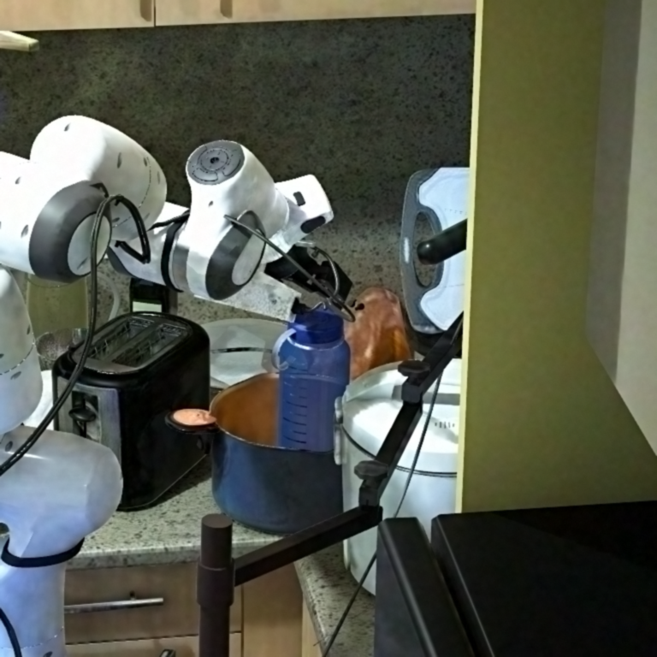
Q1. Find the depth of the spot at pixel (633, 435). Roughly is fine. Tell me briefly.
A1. Depth: 1.9 m.

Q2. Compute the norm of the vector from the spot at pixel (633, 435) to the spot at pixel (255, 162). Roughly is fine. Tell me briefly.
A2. It comes to 1.2 m.

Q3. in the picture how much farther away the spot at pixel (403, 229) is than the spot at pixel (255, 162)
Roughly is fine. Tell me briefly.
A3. I'd say 0.6 m.

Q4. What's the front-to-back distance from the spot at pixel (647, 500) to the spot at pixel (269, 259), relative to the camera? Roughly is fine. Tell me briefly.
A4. About 1.2 m further away.

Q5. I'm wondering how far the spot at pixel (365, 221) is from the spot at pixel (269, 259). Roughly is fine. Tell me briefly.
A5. ~0.8 m

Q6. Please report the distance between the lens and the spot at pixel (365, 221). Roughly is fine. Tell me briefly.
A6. 4.0 m, roughly.

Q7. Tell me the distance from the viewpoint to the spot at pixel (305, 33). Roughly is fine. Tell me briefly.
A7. That's 3.8 m.

